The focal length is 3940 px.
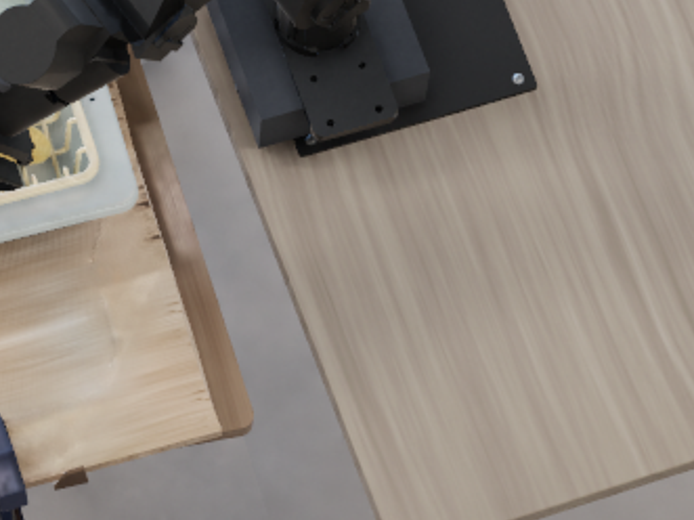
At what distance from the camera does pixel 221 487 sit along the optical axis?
3730 millimetres

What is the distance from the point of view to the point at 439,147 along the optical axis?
313.9 cm

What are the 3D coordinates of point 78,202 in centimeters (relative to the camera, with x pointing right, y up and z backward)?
(-20.3, 4.4, -298.3)

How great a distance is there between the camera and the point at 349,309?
3.080 metres

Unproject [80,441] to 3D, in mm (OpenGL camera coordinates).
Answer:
(-202, -138, -2996)

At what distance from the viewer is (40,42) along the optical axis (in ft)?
9.100

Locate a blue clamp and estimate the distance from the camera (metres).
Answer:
(3,468), 2.936 metres

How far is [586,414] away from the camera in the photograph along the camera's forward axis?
3058 millimetres

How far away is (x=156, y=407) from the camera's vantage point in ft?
9.875

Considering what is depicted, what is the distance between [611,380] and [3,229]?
48.9 cm

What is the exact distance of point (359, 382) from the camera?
305.7 centimetres

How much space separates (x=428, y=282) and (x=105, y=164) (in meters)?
0.281

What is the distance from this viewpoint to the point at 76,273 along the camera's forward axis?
10.004 ft
